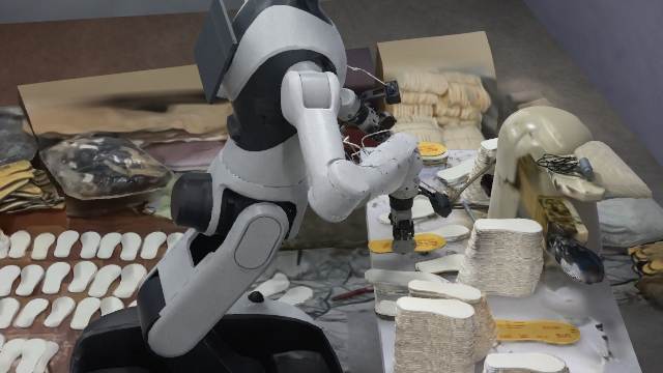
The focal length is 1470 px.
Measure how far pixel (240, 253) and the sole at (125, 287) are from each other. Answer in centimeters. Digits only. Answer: 126
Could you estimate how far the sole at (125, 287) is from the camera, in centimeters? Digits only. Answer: 486
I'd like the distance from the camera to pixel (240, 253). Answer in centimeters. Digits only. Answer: 370
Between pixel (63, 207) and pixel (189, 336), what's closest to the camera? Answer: pixel (189, 336)
